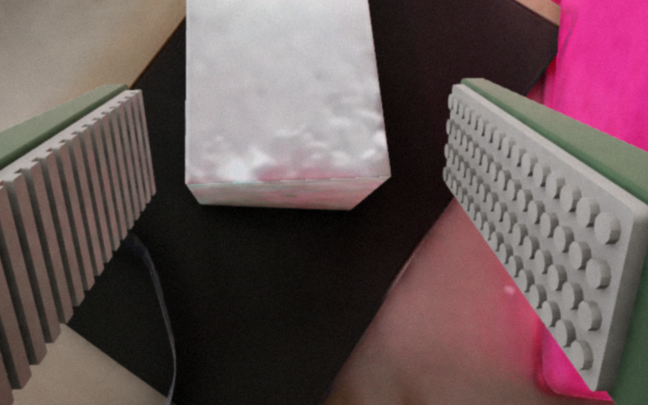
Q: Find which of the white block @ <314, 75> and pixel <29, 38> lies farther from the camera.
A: Pixel <29, 38>.
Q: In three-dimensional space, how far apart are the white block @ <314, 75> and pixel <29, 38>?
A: 4.4in.
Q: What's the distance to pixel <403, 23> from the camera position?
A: 7.5in.
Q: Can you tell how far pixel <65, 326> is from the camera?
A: 7.0in.
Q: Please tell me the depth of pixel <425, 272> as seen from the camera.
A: 7.3in.
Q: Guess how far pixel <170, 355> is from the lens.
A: 7.0in.
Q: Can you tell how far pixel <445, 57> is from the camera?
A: 7.5in.
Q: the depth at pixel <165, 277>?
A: 7.1in.
